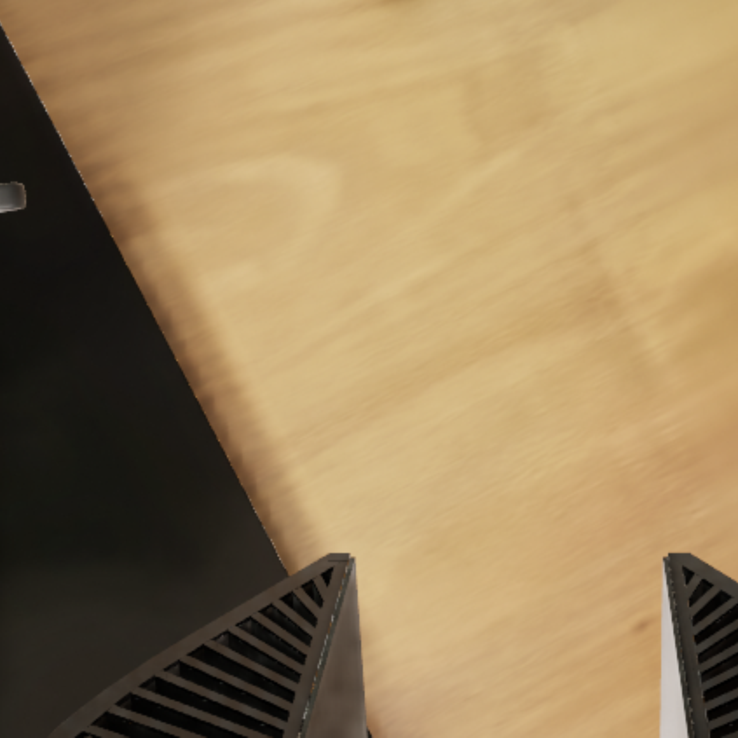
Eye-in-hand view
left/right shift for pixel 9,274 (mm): left by 124
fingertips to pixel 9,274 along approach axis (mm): 177
